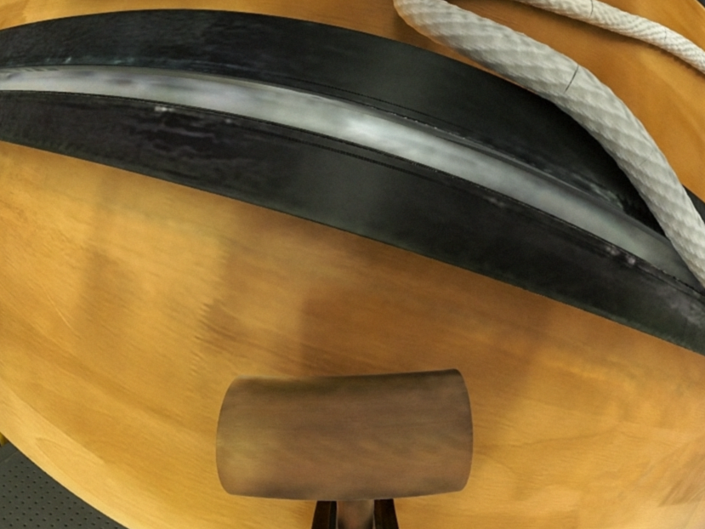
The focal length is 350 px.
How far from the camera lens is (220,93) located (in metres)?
0.111

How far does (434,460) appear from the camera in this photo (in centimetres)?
7.1

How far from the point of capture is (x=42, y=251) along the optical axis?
167 millimetres

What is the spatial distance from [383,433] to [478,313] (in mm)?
106

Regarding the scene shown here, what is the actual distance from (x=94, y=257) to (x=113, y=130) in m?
0.099

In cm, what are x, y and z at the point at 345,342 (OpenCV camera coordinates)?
(-0.3, 3.8, 16.6)

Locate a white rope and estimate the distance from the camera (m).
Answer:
(662, 190), 0.086 m

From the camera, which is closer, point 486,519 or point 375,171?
point 375,171

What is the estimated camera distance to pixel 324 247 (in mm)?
163

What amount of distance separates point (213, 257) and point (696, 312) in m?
0.236

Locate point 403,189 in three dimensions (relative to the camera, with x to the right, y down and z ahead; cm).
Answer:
(1.5, -2.3, 10.3)

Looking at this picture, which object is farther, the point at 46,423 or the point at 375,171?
the point at 46,423

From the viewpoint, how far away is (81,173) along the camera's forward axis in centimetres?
16.3

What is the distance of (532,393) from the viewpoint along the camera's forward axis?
16.6 centimetres

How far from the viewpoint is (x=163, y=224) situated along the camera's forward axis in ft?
0.537

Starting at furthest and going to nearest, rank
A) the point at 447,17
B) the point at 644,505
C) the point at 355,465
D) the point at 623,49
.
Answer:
the point at 644,505 > the point at 623,49 > the point at 447,17 > the point at 355,465

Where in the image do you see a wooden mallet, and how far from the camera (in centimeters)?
(391,454), 7.2 centimeters

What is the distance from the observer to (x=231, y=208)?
0.162 meters

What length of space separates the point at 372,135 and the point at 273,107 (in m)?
0.036
